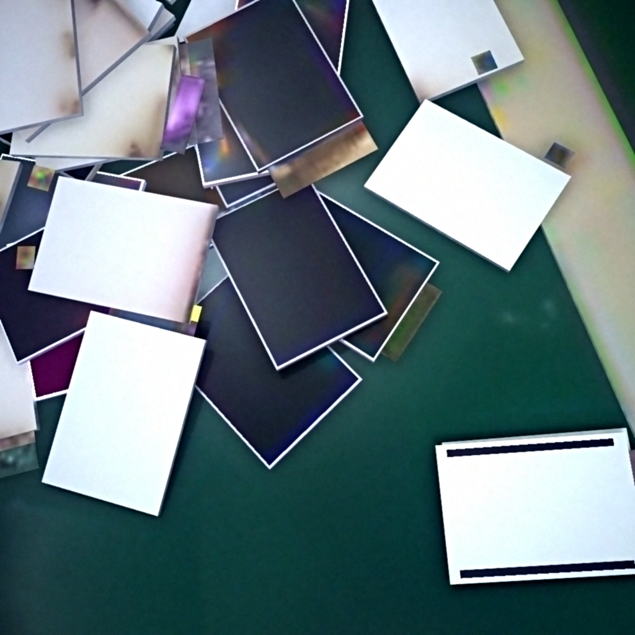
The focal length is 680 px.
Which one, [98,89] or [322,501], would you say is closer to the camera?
[322,501]

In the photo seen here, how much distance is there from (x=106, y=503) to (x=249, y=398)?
2.46 inches

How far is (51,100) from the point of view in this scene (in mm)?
255

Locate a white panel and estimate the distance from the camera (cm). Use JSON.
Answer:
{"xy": [150, 266], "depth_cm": 24.5}

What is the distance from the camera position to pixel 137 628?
229mm

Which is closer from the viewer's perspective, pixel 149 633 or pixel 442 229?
pixel 149 633

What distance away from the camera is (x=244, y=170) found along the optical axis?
0.257 meters

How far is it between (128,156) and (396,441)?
143 millimetres

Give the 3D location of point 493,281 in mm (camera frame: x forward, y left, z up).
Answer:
(249, -65, 13)

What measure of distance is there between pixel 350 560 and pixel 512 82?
191mm

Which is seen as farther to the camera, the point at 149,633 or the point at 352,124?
the point at 352,124

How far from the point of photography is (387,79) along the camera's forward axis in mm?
274

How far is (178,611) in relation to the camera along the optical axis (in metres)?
0.229

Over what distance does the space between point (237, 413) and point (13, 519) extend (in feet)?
0.290

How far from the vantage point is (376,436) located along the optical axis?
0.782 feet

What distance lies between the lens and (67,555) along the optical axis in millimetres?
237

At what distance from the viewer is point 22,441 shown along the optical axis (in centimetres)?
24.6

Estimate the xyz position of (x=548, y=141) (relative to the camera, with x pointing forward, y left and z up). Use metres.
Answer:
(0.260, -0.089, 0.067)

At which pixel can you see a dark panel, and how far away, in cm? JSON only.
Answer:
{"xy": [307, 99], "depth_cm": 25.8}
